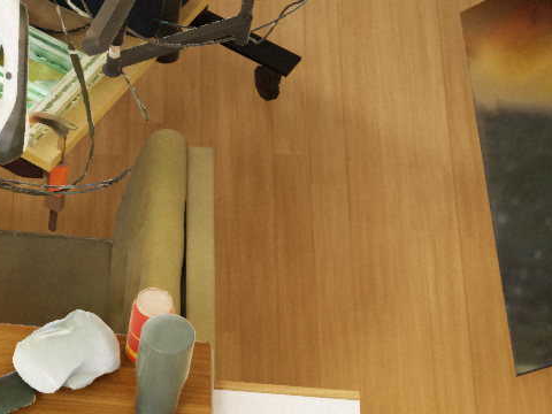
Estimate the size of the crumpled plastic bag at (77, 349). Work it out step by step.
True size ≈ 15.3 cm
Edges: (21, 377), (112, 332)
Size in pixels = √((112 − 21)² + (377 − 332)²) = 102 px
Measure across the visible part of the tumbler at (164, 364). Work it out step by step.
True size ≈ 7.6 cm
Edges: (137, 360), (188, 369)
Size in pixels = √((188 − 137)² + (369 − 360)²) = 52 px
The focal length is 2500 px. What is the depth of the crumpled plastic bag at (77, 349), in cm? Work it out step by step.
Depth = focal length × true size ÷ size in pixels = 2500 × 15.3 ÷ 102 = 375.0 cm
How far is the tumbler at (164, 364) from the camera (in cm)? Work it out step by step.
Depth = focal length × true size ÷ size in pixels = 2500 × 7.6 ÷ 52 = 365.4 cm
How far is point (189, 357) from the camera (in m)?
3.629
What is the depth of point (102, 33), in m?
3.737
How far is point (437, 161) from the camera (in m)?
5.719
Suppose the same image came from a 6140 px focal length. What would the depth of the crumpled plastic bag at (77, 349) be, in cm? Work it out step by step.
Depth = focal length × true size ÷ size in pixels = 6140 × 15.3 ÷ 102 = 921.0 cm
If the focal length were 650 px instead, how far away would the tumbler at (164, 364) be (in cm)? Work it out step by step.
Depth = focal length × true size ÷ size in pixels = 650 × 7.6 ÷ 52 = 95.0 cm
